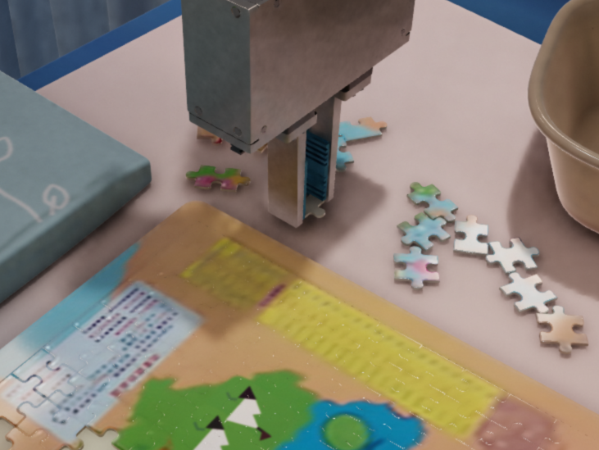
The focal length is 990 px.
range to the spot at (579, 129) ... 677 millimetres
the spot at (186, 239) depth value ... 589 millimetres
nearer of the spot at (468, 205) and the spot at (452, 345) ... The spot at (452, 345)
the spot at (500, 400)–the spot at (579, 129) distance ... 246 millimetres
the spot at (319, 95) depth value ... 524 millimetres
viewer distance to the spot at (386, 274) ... 582 millimetres
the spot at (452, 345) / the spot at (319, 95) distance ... 153 millimetres
